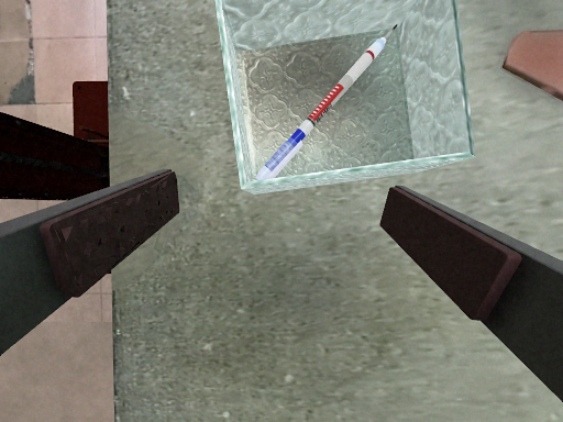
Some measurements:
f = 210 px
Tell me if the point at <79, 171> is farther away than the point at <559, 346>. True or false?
true
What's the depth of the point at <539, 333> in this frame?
The camera is separated from the point at <539, 333> by 4.1 cm.
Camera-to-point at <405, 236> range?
In this image, the depth of the point at <405, 236> is roughly 8.1 cm.
